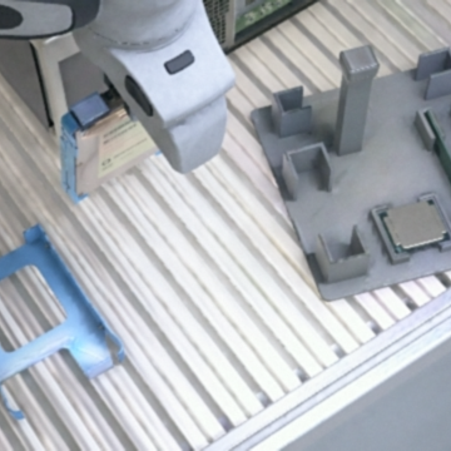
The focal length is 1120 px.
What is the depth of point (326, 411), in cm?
95.9
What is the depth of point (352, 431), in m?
1.11
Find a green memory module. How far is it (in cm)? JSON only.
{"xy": [447, 168], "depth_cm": 105.2}
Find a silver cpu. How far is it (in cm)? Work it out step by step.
Pixel: (414, 234)
Edges: (387, 233), (442, 219)
Apparent size = √((442 - 387)² + (233 - 219)²) = 57 px
Real size ≈ 5.2 cm
Depth = focal length × real size / apparent size = 1120 × 5.2 / 57 = 102.2 cm
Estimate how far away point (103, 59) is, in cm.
77.6
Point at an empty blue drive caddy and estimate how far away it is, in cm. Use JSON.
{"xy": [82, 342], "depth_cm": 101.6}
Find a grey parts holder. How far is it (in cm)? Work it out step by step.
Pixel: (362, 164)
Edges: (340, 52), (426, 276)
Apparent size = √((426 - 340)² + (276 - 52)²) = 240 px
Real size ≈ 21.7 cm
Depth = focal length × real size / apparent size = 1120 × 21.7 / 240 = 101.3 cm
